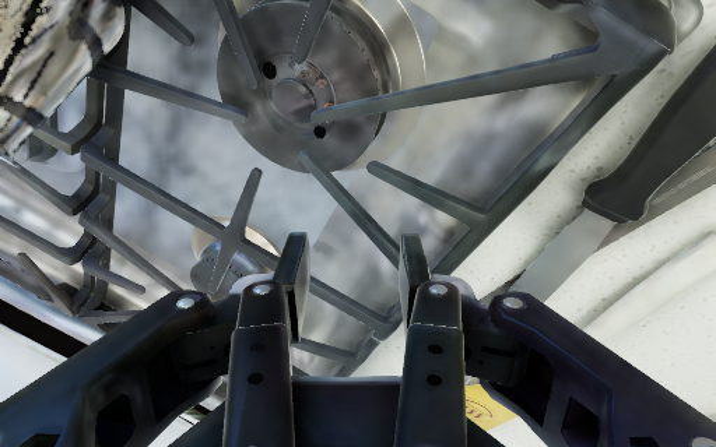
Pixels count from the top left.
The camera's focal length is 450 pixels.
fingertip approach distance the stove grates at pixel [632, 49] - 54 mm
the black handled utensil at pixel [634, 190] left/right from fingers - right by 156 mm
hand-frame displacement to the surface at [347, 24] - left by 4 mm / up by 80 mm / forward by 145 mm
